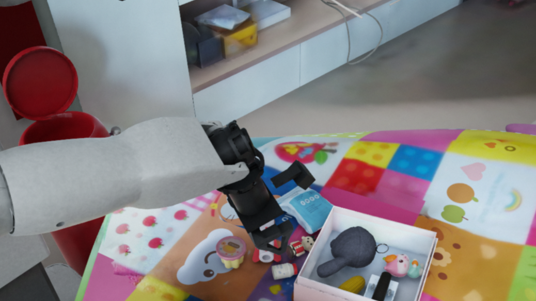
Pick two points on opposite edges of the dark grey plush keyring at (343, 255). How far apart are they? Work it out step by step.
Real size ≈ 12.7 cm
Opposite edges: (317, 275), (373, 235)
Size in pixels = √((373 - 317)² + (275 - 235)²) = 69 px
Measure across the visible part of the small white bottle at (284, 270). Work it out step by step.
Real size ≈ 4.9 cm
Opposite edges: (272, 273), (297, 268)
Size in pixels = √((297 - 272)² + (273 - 268)²) = 25 px
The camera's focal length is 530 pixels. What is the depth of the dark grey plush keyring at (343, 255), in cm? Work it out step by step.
Depth = focal length · real size / size in pixels = 530 · 12.7 / 69 = 97.6 cm
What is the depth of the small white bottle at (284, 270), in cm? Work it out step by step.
Depth = focal length · real size / size in pixels = 530 · 4.9 / 25 = 103.9 cm
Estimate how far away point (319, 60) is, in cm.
241.3
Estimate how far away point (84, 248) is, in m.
1.481
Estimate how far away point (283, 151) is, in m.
1.250
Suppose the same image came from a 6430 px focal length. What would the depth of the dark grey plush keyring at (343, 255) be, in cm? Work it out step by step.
Depth = focal length · real size / size in pixels = 6430 · 12.7 / 69 = 1183.5 cm
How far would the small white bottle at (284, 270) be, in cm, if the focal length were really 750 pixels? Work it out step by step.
Depth = focal length · real size / size in pixels = 750 · 4.9 / 25 = 147.0 cm
